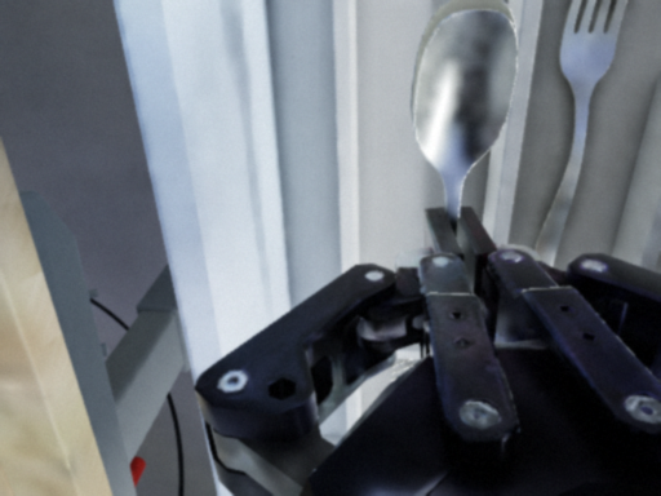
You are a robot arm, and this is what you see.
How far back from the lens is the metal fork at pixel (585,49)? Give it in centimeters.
23.0 cm
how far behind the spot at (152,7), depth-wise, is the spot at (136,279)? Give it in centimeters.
110.8 cm
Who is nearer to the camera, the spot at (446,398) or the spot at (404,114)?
the spot at (446,398)
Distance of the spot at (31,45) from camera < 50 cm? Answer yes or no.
no
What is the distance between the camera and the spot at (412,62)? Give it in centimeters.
24.2 cm
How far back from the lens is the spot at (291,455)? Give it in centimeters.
8.7 cm
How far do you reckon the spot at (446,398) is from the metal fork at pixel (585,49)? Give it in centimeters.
21.8 cm
